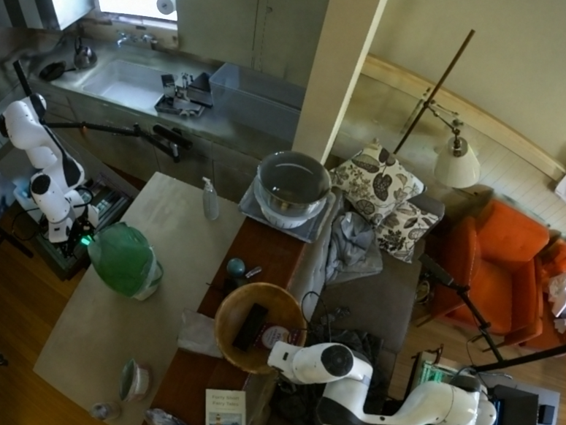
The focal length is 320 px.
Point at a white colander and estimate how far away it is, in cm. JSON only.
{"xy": [270, 216], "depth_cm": 111.3}
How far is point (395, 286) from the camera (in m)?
1.85
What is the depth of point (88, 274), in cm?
117.9
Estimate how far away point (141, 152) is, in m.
2.01
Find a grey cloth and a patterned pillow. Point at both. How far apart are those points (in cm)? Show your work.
Grey cloth: pixel (343, 260), depth ≈ 180.1 cm
Patterned pillow: pixel (394, 233), depth ≈ 186.0 cm
Difference across the image ≈ 36.3 cm
Depth difference = 186.0 - 180.1 = 5.9 cm
Straight-line distance = √(difference across the image² + depth difference²) = √(36.3² + 5.9²) = 36.8 cm
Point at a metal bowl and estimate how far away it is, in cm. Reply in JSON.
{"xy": [293, 197], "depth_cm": 122.8}
